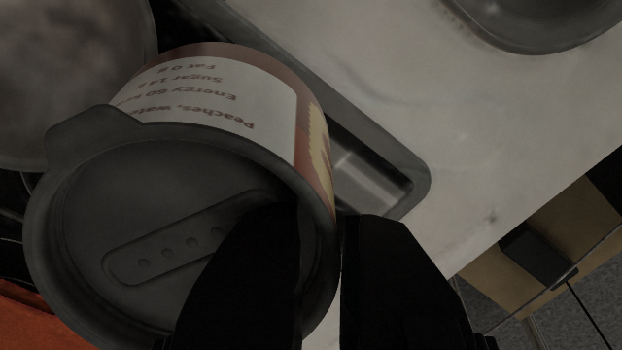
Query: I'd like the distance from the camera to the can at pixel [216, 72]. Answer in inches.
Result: ~4.9 in.
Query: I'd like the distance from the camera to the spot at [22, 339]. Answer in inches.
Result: ~10.6 in.
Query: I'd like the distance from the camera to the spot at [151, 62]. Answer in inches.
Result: ~5.6 in.
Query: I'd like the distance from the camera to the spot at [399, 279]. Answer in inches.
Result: ~3.6 in.
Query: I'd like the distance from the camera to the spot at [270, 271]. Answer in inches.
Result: ~3.6 in.
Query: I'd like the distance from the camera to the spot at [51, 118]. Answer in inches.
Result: ~8.0 in.
